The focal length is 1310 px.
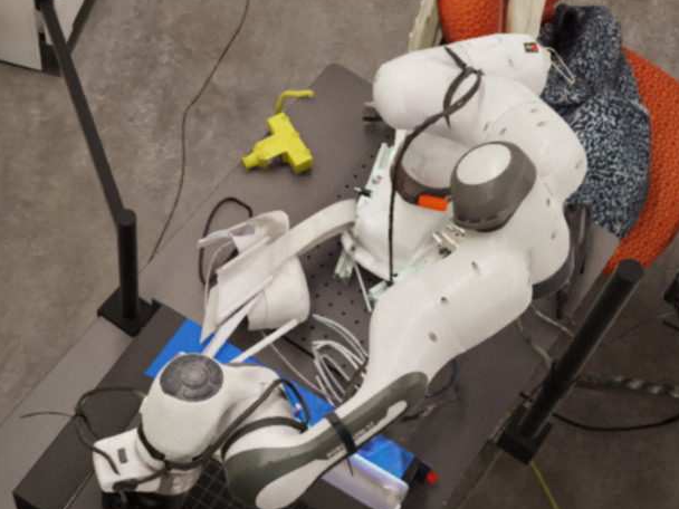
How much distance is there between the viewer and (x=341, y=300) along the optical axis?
208.8 cm

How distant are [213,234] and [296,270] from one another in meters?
0.146

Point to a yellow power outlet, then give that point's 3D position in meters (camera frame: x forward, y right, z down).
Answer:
[283,142], at (2.196, -0.094, -0.188)

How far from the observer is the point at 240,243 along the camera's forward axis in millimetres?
2018

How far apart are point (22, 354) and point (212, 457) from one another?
1245mm

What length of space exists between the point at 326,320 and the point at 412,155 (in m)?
0.295

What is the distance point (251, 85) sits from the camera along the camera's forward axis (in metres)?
3.211

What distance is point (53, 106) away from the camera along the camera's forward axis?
3111mm

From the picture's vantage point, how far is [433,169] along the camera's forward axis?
195.4cm

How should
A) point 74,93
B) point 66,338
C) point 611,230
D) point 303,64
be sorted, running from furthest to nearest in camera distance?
point 303,64 → point 66,338 → point 611,230 → point 74,93

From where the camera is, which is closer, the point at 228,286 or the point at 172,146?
the point at 228,286

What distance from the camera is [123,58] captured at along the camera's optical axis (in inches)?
126.15

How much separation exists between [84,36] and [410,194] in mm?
1499

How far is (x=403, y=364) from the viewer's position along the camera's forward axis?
149.5 cm

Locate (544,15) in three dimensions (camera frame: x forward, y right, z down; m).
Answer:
(2.644, 0.412, -0.482)

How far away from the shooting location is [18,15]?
2.966 metres

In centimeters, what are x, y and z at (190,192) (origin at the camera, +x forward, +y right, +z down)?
(304.0, -34.5, -14.4)

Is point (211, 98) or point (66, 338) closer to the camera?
point (66, 338)
